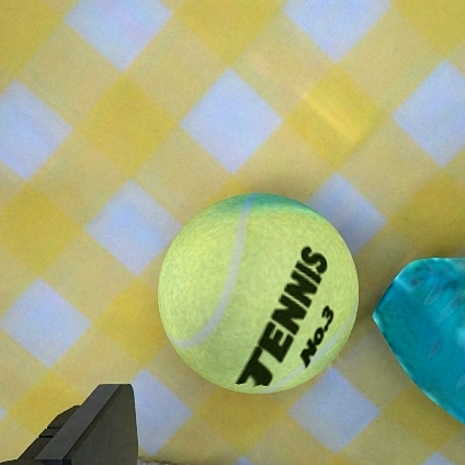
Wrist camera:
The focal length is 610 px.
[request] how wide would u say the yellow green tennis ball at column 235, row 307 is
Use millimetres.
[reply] 62mm.
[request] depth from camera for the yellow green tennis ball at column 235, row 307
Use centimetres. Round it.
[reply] 17cm.
